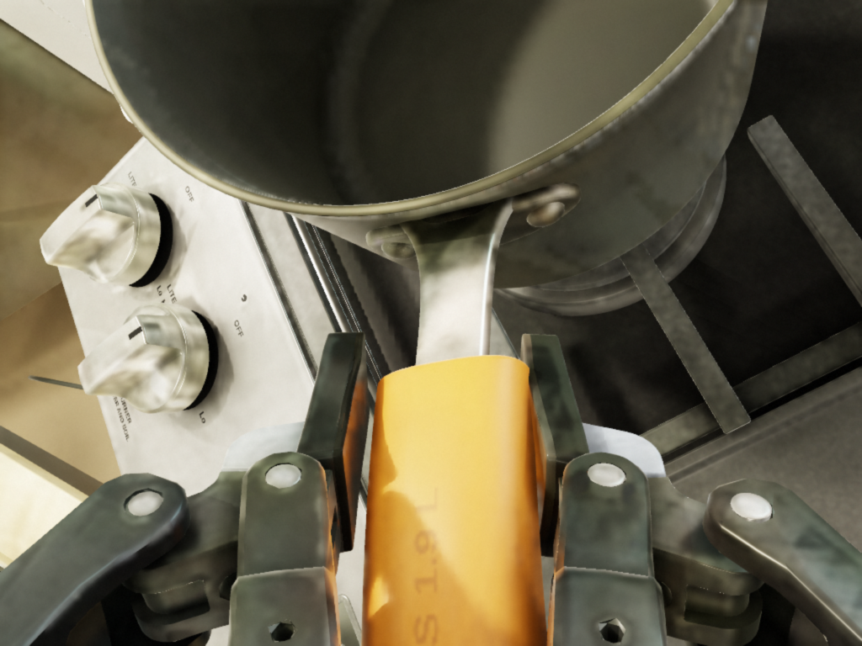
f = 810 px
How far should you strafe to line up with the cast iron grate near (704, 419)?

right by 9.7 cm

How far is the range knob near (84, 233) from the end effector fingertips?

27.9 cm

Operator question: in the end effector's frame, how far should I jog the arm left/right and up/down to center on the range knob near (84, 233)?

left by 16.4 cm, down by 6.8 cm

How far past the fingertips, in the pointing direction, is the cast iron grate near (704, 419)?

10.5 cm

